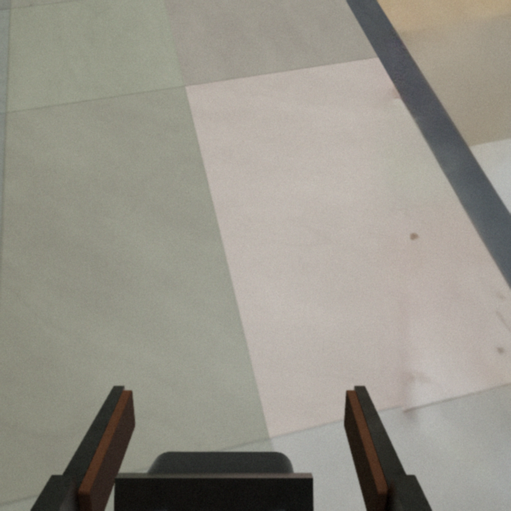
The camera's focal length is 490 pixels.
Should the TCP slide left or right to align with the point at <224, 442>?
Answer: Left, I think.
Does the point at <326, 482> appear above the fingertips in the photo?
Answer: No.
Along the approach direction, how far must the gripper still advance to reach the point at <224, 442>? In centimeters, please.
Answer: Roughly 31.4 cm.
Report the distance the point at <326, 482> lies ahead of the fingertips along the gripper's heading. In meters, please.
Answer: About 0.283 m, forward only.
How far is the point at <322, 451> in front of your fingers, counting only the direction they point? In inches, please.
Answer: 12.1 in along the approach axis.
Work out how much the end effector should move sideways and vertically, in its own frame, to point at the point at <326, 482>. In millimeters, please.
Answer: Go 83 mm right and 300 mm down.
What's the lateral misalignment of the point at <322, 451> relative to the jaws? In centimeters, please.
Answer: Roughly 8.2 cm right.
